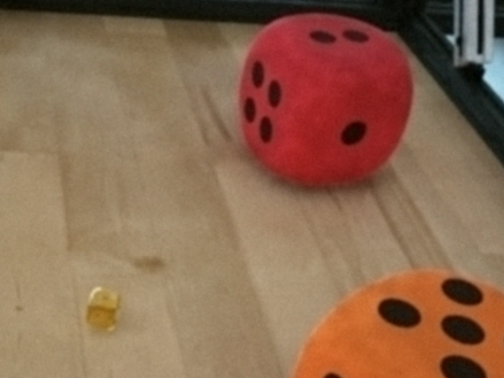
gripper aperture needed for the large red die @ (342, 71)? Around 10.4 centimetres.
Which one is deeper in the image, the large orange die @ (448, 371) or the tiny yellow die @ (103, 310)? The tiny yellow die.
Tell me the distance between the camera and the large red die @ (342, 71). Around 50.3 centimetres.
